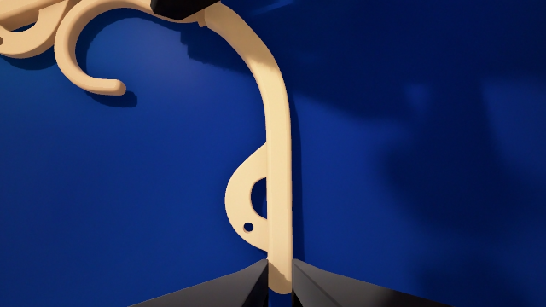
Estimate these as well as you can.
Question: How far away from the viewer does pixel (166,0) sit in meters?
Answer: 0.102 m

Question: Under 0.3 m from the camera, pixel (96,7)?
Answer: Yes

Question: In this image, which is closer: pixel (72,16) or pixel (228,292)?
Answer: Pixel (228,292)

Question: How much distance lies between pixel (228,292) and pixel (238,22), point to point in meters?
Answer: 0.109 m

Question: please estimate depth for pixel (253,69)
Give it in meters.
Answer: 0.115 m

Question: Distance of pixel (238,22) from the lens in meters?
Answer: 0.117 m

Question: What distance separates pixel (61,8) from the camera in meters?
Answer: 0.121 m

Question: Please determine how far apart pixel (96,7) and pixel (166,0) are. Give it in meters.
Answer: 0.046 m

